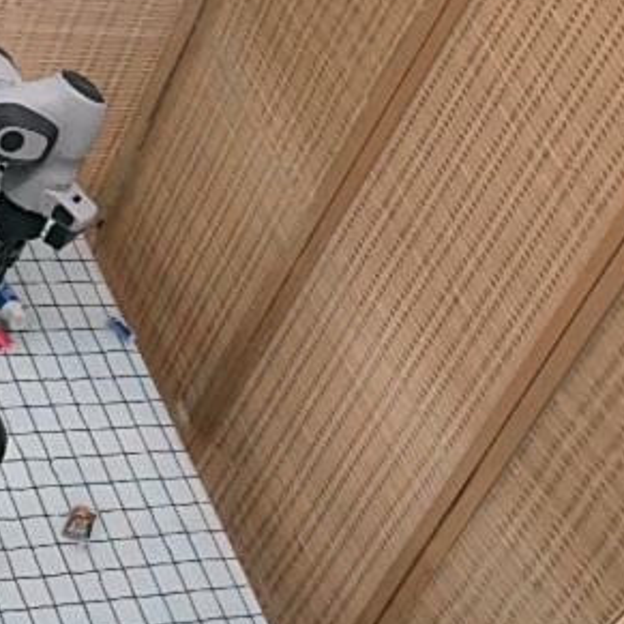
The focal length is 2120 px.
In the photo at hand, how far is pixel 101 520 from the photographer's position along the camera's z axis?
2800 millimetres

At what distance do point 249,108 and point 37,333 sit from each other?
1.715 feet

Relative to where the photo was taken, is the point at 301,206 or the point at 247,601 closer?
the point at 247,601

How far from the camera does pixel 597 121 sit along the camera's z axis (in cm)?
259.8

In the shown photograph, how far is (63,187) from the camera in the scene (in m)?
2.73

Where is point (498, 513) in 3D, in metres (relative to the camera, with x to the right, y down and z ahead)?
(0.245, 0.265, 2.791)

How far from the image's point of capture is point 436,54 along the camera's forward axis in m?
2.87

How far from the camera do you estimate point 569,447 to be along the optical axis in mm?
2677

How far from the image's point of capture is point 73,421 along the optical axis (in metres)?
2.91

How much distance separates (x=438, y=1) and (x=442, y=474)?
642 millimetres

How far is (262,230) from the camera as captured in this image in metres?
3.23

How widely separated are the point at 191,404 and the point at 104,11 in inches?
25.17

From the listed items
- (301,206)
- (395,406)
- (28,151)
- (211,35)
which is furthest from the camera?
(211,35)

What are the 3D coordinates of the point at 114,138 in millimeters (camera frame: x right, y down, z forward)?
(-330, -290, 3533)

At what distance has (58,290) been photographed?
3.09m

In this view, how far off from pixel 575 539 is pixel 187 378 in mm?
918

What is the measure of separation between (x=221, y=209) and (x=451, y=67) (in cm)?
61.1

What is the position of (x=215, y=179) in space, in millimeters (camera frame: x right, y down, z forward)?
(-153, -211, 3358)

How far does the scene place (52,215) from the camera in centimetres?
273.1

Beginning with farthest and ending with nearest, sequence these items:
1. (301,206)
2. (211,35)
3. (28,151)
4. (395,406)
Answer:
(211,35) > (301,206) > (395,406) > (28,151)

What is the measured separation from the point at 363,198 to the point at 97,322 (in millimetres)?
427

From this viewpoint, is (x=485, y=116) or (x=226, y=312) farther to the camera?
(x=226, y=312)

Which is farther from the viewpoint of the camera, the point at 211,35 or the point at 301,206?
the point at 211,35
